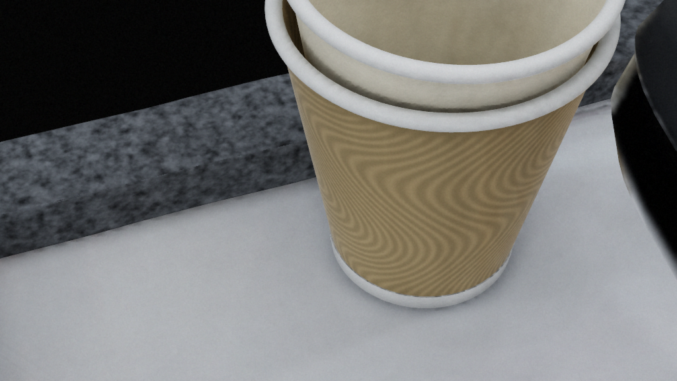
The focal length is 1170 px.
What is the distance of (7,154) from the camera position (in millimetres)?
341

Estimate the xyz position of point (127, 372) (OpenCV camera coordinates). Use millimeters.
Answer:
(-57, 49, 313)

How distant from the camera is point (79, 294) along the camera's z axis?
33.0 cm

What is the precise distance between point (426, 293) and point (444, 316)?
10 mm

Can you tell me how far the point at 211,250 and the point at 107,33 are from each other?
1.208 meters

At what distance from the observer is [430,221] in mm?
289

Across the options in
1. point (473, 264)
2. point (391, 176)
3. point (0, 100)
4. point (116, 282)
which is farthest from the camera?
point (0, 100)

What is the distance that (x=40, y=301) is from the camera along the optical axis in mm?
328

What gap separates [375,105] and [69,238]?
5.03 inches

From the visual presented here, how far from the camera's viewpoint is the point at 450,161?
0.266 metres

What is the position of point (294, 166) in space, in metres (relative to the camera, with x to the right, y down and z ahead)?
(-0.013, -0.007, 0.352)

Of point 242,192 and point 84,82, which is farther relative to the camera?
point 84,82

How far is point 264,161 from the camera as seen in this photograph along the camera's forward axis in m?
0.346

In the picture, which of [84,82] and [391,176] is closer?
[391,176]

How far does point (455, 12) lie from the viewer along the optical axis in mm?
320

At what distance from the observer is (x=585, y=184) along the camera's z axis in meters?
0.359

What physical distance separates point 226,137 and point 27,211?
0.200 ft
